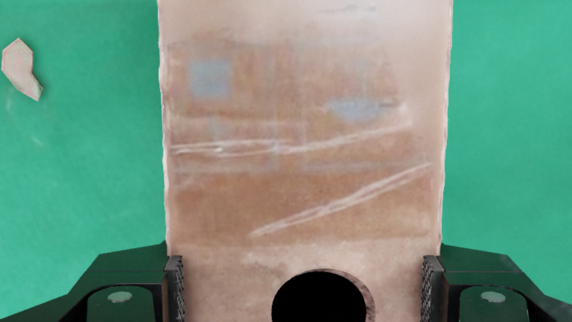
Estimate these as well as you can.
What's the depth to the surface at (563, 270)?
15.7 inches
What's the range from the camera to the surface at (409, 5)?
4.6 inches
From this vantage point, how far off is the surface at (168, 24)?
4.7 inches
If you measured straight from the surface at (563, 270) to the surface at (530, 86) with a ruler, what would you get?
4.4 inches
Quick one: the surface at (454, 206) or the surface at (291, 153), which is farther out from the camera?
the surface at (454, 206)
Between the surface at (530, 86) and the surface at (177, 127), which is at greater depth?
the surface at (530, 86)
Find the distance between the surface at (291, 153) and the surface at (409, 5).
1.3 inches
